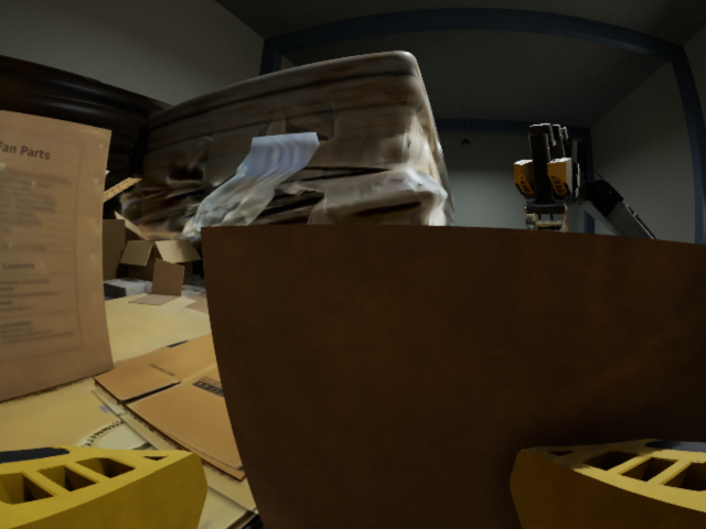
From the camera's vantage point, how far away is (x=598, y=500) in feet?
0.099

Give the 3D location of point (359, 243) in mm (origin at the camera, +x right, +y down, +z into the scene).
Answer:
(2, -7, 99)

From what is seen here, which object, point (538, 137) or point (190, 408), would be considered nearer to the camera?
point (538, 137)

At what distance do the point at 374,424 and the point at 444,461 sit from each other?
0.028 metres

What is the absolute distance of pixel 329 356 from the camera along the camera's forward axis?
11.0 centimetres

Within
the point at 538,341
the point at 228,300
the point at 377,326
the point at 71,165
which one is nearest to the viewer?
the point at 538,341

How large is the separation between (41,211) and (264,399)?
1.955ft

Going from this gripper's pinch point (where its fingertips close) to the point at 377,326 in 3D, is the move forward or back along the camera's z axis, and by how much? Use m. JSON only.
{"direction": "forward", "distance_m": 0.034}

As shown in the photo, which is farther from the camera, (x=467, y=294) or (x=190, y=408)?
(x=190, y=408)

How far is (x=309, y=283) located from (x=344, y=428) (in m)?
0.058

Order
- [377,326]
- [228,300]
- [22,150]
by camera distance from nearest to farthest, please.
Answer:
[377,326] < [228,300] < [22,150]

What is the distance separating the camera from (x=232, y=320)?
5.78 inches

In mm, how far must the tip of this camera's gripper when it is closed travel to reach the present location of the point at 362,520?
80

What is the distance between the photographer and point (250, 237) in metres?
0.130

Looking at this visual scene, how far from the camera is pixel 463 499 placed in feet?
0.266

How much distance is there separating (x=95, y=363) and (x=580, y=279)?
73.6 cm

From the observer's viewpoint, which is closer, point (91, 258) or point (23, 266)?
point (23, 266)

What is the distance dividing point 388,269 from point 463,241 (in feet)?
0.081

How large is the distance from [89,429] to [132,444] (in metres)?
0.089

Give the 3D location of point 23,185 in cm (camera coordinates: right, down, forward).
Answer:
(-59.0, -14.1, 31.5)

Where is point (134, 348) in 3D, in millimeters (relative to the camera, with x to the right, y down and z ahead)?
(-562, 217, 637)

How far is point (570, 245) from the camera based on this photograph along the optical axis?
64mm

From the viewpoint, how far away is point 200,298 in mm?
1238

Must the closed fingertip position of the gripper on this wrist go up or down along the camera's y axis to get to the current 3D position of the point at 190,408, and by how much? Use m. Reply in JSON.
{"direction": "down", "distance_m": 0.191}

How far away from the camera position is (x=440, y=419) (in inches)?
3.40

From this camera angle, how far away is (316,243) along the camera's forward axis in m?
0.109

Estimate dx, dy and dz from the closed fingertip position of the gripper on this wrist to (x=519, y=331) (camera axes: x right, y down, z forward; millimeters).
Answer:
(42, -36, 9)
